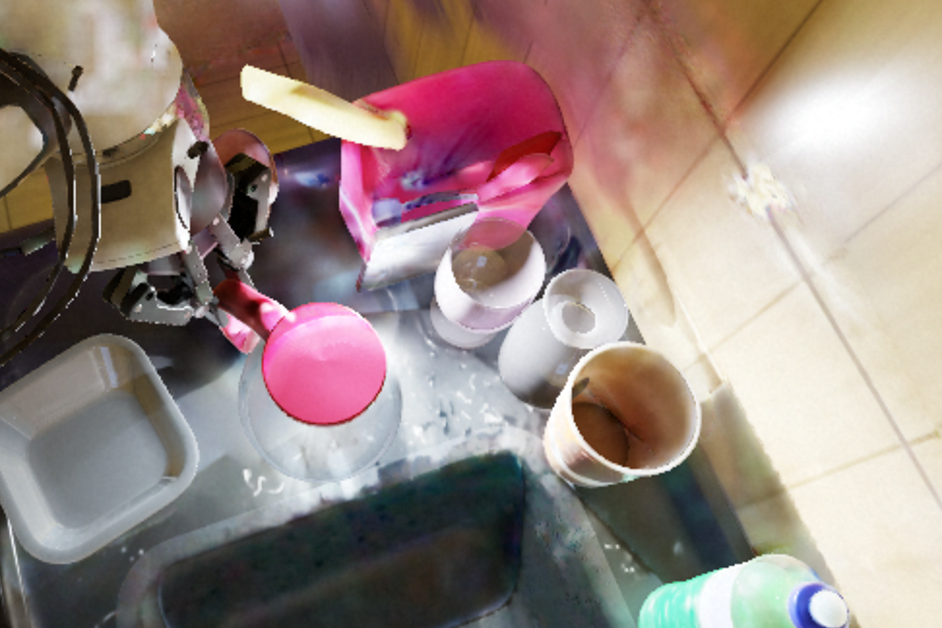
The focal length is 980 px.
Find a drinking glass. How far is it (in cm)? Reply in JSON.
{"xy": [508, 256], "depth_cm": 72.0}
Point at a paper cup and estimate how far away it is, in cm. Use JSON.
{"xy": [636, 417], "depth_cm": 70.5}
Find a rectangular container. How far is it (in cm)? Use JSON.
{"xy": [95, 456], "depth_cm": 71.0}
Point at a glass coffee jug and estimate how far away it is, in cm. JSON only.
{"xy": [305, 413], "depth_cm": 61.6}
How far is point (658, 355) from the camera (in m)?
0.633
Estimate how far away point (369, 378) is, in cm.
62.6
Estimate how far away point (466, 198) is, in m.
0.680
